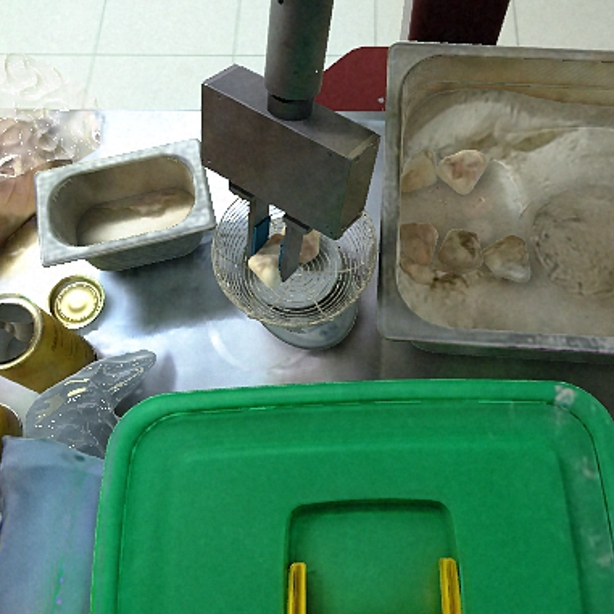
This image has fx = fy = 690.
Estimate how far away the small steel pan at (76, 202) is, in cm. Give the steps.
Physical span ≈ 17.9 cm
Edge pixels: (37, 230), (211, 192)
Span in pixels = √((211 - 37)² + (230 - 192)²) = 178 px
Distance from the camera = focal length · physical span / span in pixels = 690 · 17.9 / 178 = 69.4 cm
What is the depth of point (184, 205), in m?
0.77
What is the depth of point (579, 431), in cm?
56.1
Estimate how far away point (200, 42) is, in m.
1.96
